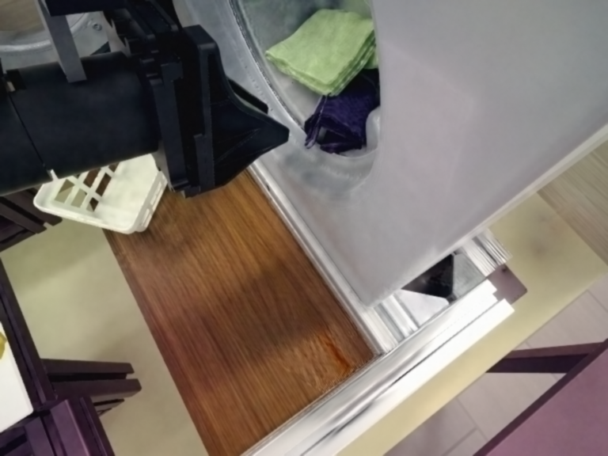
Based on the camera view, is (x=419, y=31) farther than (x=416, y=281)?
No

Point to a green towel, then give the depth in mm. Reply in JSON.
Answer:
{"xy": [333, 46], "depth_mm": 302}

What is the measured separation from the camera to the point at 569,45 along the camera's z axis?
3.14 inches

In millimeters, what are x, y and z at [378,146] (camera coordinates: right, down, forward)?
(35, -38, 173)

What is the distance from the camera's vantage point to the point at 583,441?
46.0 cm

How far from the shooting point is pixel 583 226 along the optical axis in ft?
1.788

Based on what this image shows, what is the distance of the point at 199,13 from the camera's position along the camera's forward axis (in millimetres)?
335

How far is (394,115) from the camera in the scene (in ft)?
0.484

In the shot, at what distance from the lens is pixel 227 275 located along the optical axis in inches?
15.48

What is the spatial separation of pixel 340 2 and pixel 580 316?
1.374 m

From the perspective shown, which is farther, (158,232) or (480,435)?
(480,435)

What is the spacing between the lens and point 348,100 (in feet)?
0.958

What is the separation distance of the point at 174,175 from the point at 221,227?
191 millimetres

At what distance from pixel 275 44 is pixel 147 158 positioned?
0.207m

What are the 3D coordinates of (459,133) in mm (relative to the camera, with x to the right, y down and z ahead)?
(51, -31, 122)

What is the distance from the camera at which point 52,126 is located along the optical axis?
0.175 meters

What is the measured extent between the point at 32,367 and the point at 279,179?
261 millimetres

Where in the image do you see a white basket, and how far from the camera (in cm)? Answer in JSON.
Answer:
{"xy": [132, 194], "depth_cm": 42.2}

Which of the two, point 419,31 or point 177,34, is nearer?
point 419,31
